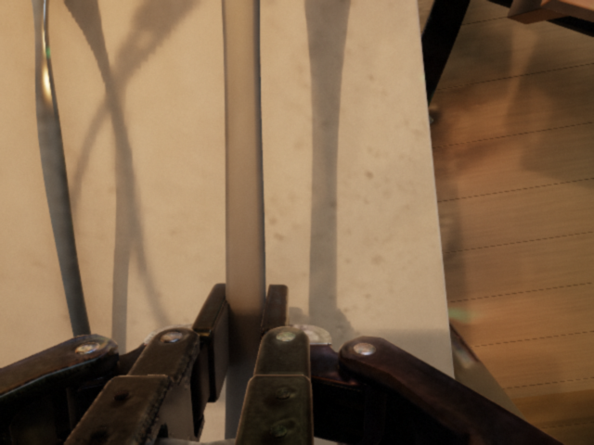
Is the spot at pixel [514, 171] farther from the camera than the spot at pixel [15, 69]?
[A] Yes [B] No
Answer: [A]
Guess how far the spot at pixel [312, 149] is from the lens.
[A] 19.6 cm [B] 11.0 cm [C] 6.2 cm
Answer: [A]
the depth at the spot at pixel [503, 37]?
[A] 469.1 cm [B] 101.5 cm [C] 281.6 cm [D] 169.1 cm
Answer: [B]
Find the distance between the spot at pixel [563, 12] and the camera.
[A] 156.0 cm [B] 72.5 cm [C] 33.7 cm [D] 335.3 cm
Answer: [C]
Let me know the depth of the spot at pixel [392, 194].
[A] 36.2 cm [B] 65.9 cm [C] 19.9 cm
Answer: [C]
Estimate the camera's range to the spot at pixel [26, 169].
[A] 37.3 cm [B] 20.3 cm
Answer: [B]
If you measured straight from the spot at pixel [26, 169] to the spot at pixel [514, 171] with a ruler, what would you get?
[A] 112.1 cm [B] 68.3 cm
Answer: [A]
distance from the spot at pixel [563, 12] to the spot at pixel [15, 69]?
[A] 90.8 cm [B] 39.1 cm [C] 25.6 cm [D] 59.6 cm
Answer: [B]
